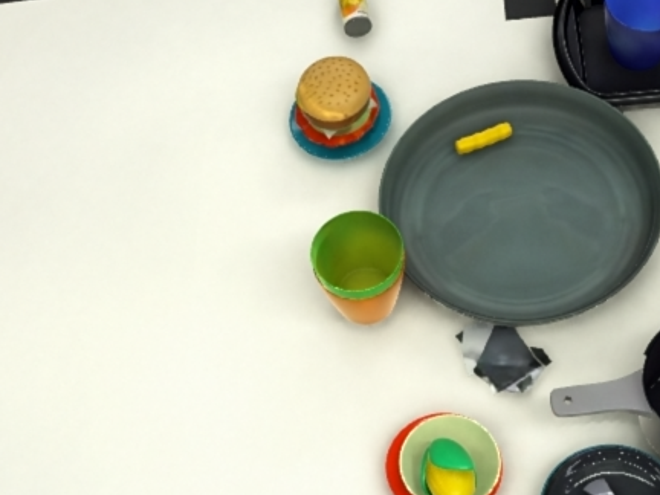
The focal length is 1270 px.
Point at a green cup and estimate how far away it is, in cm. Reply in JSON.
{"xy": [336, 249], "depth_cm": 110.5}
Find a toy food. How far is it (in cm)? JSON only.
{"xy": [448, 488], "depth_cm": 99.1}
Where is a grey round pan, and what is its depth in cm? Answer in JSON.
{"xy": [540, 199], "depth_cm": 115.3}
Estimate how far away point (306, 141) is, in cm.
121.6
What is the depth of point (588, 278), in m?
1.112
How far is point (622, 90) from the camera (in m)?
1.194
